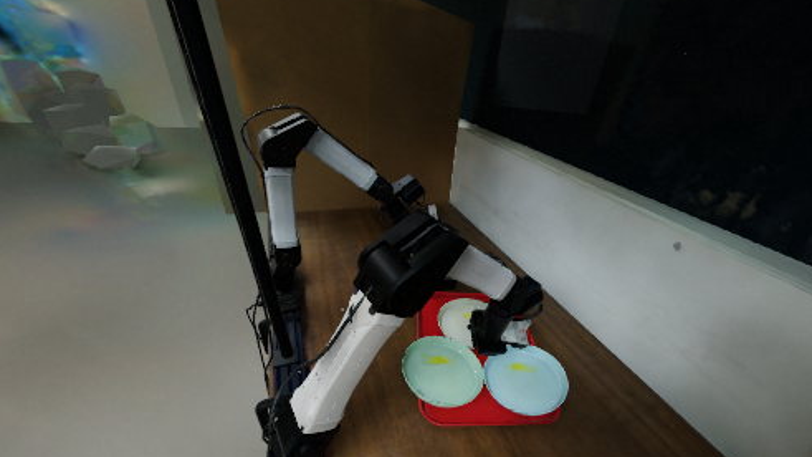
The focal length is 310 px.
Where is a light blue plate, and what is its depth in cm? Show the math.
Pixel: (518, 380)
Edges: (484, 380), (566, 380)
Apparent span = 566 - 484 = 82 px
Physical span ≈ 18.3 cm
Depth = focal length * physical span / apparent span = 310 * 18.3 / 82 = 69.2 cm
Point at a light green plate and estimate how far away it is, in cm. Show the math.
Pixel: (440, 371)
Edges: (405, 353), (479, 390)
Apparent span = sqrt((479 - 405)^2 + (390 - 353)^2) = 83 px
Physical span ≈ 18.2 cm
Depth = focal length * physical span / apparent span = 310 * 18.2 / 83 = 68.0 cm
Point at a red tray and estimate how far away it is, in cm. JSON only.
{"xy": [495, 414], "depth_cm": 64.1}
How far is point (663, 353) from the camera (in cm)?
71.2
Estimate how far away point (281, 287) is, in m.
0.817
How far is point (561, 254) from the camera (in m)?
0.953
